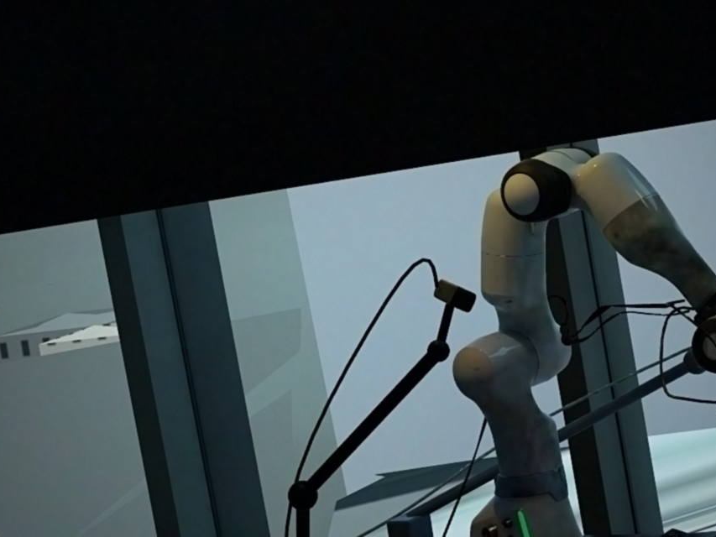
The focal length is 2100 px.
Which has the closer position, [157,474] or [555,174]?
[555,174]

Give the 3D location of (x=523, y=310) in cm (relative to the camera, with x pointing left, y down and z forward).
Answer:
(-28.0, 7.0, 354.6)

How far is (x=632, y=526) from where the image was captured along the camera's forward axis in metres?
4.47

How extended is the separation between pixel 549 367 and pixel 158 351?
1.34 m

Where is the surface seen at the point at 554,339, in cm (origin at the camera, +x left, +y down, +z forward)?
(-33.7, 12.2, 359.2)

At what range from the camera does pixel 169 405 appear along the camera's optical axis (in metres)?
4.71

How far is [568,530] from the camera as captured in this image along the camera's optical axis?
11.752ft

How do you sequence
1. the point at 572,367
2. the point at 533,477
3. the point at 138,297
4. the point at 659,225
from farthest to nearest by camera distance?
the point at 138,297 > the point at 572,367 > the point at 533,477 > the point at 659,225

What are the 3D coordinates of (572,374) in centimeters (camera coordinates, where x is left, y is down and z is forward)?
(-44.1, 21.8, 429.7)

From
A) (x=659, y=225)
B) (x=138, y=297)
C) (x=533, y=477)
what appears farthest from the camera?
(x=138, y=297)

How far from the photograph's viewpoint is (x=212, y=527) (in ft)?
15.84

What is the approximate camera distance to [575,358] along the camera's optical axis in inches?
168.90

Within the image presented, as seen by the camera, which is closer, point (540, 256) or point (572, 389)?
point (540, 256)

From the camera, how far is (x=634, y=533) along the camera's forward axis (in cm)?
448.7

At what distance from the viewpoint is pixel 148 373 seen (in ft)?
15.24

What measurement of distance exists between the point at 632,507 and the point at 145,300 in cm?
116.3

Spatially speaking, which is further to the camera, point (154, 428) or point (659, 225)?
point (154, 428)

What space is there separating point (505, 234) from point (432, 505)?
78.3 cm

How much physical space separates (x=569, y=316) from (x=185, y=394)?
3.241 feet

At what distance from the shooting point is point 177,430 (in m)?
4.73

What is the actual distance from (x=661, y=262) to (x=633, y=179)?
0.14 metres

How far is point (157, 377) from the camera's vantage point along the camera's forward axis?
4.67 meters

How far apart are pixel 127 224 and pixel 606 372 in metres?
1.10
